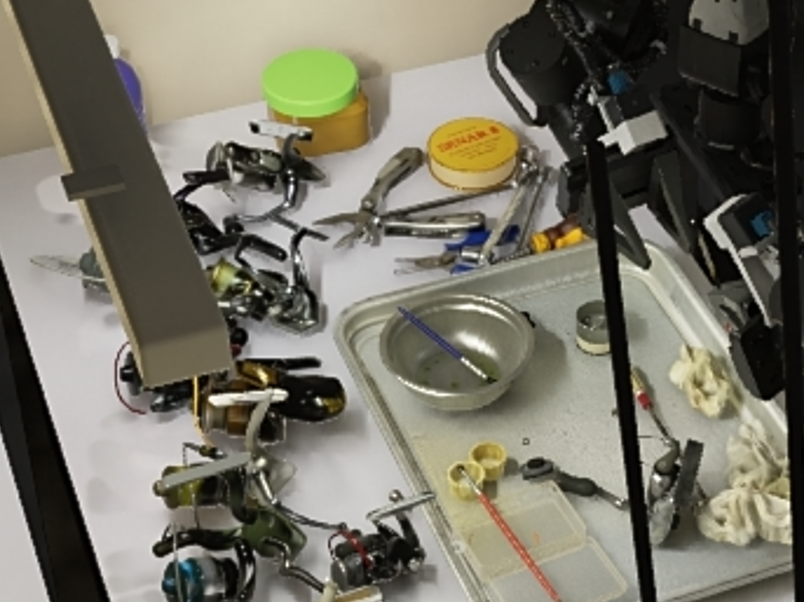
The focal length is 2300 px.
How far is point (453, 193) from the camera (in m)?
2.221
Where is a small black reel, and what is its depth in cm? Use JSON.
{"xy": [373, 572], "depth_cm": 177.7}
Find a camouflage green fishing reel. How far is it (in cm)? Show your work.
Position in the image: (181, 584)
Opposite edges: (166, 566), (285, 517)
Size in the image = sqrt((285 - 166)^2 + (566 - 517)^2) = 129 px
Actual size: about 10.0 cm
Depth = focal length * actual size / size in the image = 2300 * 10.0 / 129 = 178.3 cm
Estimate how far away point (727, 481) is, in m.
1.907
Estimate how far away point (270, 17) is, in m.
2.280
